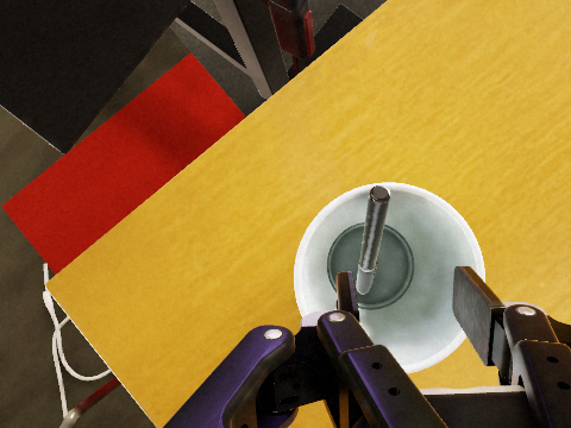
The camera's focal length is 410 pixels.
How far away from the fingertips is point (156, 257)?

23.7 cm

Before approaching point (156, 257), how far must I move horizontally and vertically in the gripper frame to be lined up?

16.9 cm to the left, then 4.7 cm down

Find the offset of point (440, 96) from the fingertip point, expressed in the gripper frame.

6.6 cm to the right, then 7.9 cm up, then 19.7 cm forward

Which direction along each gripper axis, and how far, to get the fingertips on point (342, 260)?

1.8 cm to the left, then 4.7 cm down, then 14.8 cm forward

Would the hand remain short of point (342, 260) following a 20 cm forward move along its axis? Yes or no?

no

